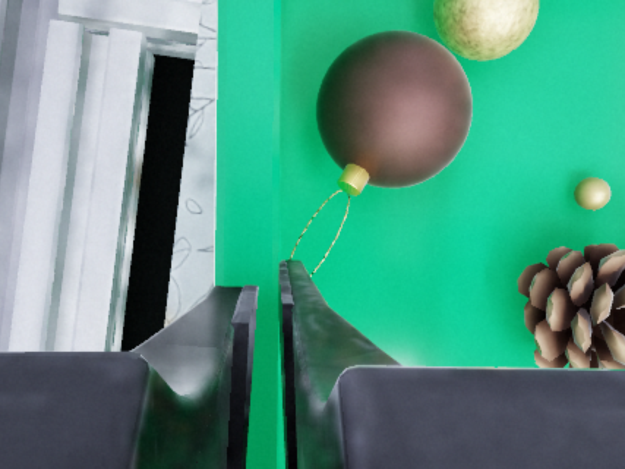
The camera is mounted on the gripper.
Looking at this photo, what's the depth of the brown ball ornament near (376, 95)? Estimated at 145 millimetres.
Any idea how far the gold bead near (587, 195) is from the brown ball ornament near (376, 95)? ~78 millimetres
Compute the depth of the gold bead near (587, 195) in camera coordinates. Around 184 millimetres.
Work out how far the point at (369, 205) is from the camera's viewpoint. 183 millimetres, roughly.
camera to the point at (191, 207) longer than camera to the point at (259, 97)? Yep.
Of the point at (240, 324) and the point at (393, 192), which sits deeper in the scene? The point at (393, 192) is deeper.
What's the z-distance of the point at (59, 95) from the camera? It's about 200 millimetres away.
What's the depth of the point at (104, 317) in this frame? Estimated at 199 millimetres.
